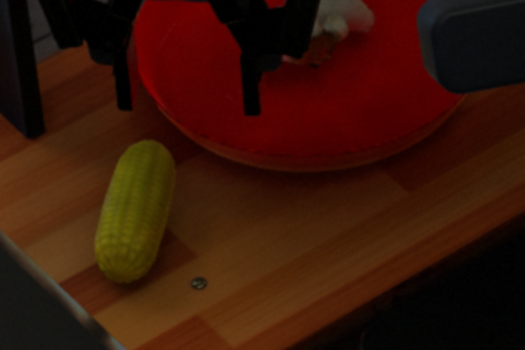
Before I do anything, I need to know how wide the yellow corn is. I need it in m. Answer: 0.03 metres.
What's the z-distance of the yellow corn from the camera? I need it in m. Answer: 1.85 metres.
